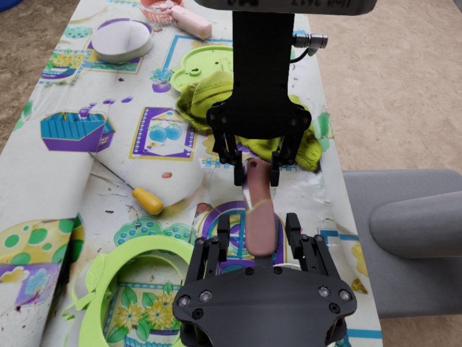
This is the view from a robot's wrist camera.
1. how far in front of the tool tip is the orange handled screwdriver, along the approach
(in millimetres) Number only.
160
2. How big is the gap between the gripper tips and the pink handled knife at [259, 199] (millimetres)? Number only.
42
3. Gripper frame: the spot at pixel [275, 246]'s up/down offset from the tool axis (millimetres)?
down 124
4. Q: lateral offset of the orange handled screwdriver from the end effector's fingertips. (in millimetres)
left 188
5. Which one is less far from the gripper tips: the spot at pixel [134, 310] or the spot at pixel [272, 63]?
spot at pixel [272, 63]
6. How far forward of the tool tip is the spot at pixel [275, 246], along the tool axis (millimetres)? Number only.
91
7. Which direction, left or right, aligns the end effector with the spot at pixel [275, 246]?
right
